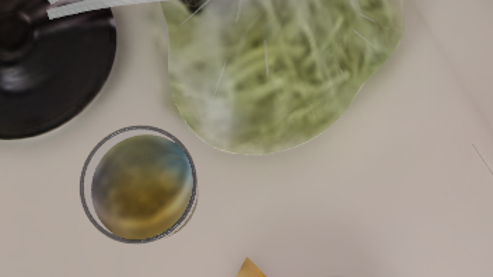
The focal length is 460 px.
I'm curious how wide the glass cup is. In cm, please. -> 6.7
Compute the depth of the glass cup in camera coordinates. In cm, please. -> 29.1
